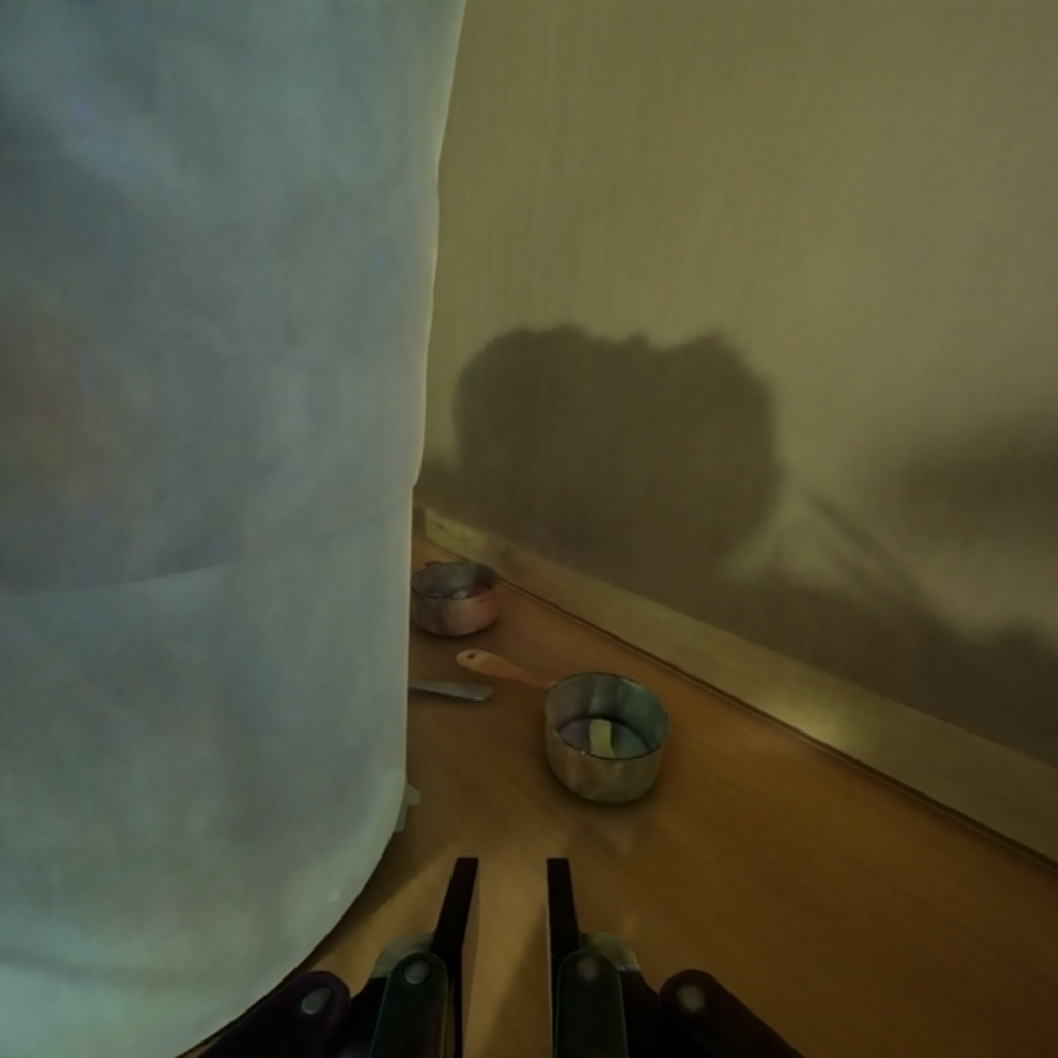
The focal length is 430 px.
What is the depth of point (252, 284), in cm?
6.8
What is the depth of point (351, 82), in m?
0.064
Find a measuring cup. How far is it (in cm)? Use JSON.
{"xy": [438, 580], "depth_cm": 38.3}
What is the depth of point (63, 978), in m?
0.097
